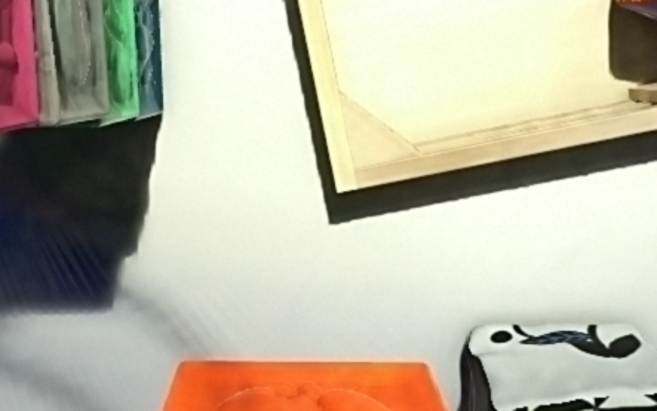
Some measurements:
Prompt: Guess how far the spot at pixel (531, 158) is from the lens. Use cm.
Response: 38.4 centimetres

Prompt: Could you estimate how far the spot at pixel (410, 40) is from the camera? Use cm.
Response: 37.2 centimetres

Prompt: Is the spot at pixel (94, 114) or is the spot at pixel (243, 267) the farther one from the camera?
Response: The spot at pixel (243, 267)

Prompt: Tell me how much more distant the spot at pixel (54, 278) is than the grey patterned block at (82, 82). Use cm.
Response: 14.9 centimetres

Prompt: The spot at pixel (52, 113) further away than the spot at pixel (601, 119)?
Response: No

